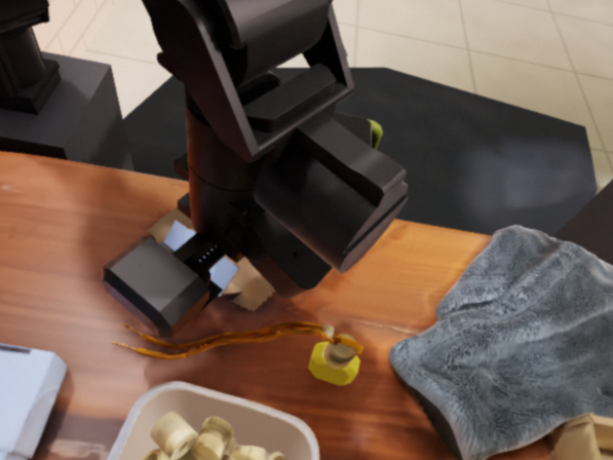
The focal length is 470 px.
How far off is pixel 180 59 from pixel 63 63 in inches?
17.00

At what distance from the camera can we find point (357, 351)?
0.334m

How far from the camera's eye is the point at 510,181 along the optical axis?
1.280 metres

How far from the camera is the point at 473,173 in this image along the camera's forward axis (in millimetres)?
1271

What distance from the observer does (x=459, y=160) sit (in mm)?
1291

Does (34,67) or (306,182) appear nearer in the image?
(306,182)

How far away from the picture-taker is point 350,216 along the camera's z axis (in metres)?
0.216

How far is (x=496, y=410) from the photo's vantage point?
1.183 feet

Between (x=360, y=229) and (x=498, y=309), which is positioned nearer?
(x=360, y=229)

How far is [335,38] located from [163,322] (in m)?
0.191

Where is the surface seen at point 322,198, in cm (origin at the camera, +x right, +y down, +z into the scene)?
(0.8, -1.5, 22.1)

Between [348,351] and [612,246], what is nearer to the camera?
[348,351]

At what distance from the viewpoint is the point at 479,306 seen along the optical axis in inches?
16.67

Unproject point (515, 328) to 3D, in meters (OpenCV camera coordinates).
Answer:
(0.177, 0.083, 0.392)

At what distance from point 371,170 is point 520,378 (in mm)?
269

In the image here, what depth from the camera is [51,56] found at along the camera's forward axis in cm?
55.0

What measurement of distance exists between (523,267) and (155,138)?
3.162 feet
